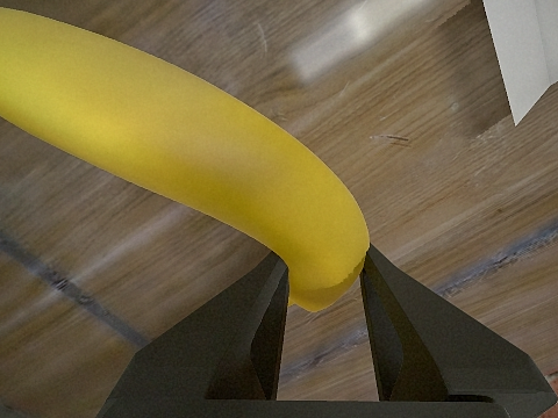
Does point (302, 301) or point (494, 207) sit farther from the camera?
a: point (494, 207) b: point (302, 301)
a: point (494, 207)
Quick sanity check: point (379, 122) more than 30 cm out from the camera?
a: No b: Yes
a: No
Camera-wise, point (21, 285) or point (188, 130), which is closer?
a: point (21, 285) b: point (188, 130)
b: point (188, 130)
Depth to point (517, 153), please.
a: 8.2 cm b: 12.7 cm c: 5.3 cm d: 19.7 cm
d: 19.7 cm
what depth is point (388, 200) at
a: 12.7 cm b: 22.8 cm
b: 22.8 cm
